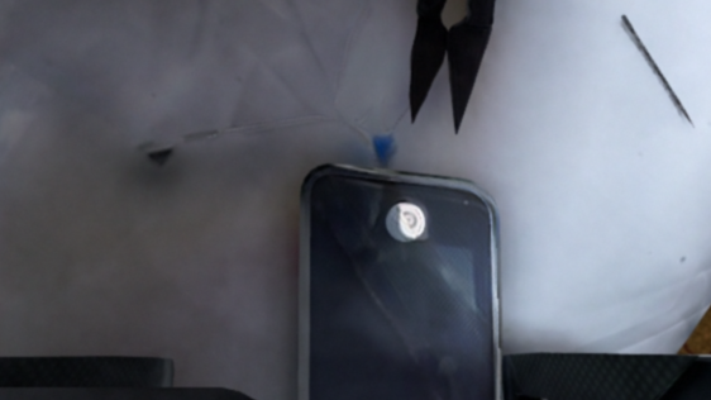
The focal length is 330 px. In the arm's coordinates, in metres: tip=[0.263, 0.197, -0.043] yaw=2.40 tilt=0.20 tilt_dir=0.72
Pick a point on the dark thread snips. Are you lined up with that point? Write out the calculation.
Dark thread snips: at (434, 36)
Spot straight below the gripper: (345, 338)
Gap right in the picture ~ 0.032 m
Gap up in the picture ~ 0.110 m
Picture right, in the arm's axes = (cos(yaw), sin(yaw)) = (cos(2.40), sin(2.40)) = (-0.737, 0.675)
Picture up, in the arm's axes = (-sin(yaw), cos(yaw)) = (-0.675, -0.737)
Move = gap right * picture right + gap up * picture up = 0.032 * (-0.737, 0.675) + 0.110 * (-0.675, -0.737) = (-0.098, -0.059) m
New position = tip + move = (0.263, 0.197) + (-0.098, -0.059) = (0.165, 0.138) m
Length of the move = sqrt((-0.098)**2 + (-0.059)**2) = 0.114 m
Lined up (within 0.02 m)? 0.114 >= 0.02, so no
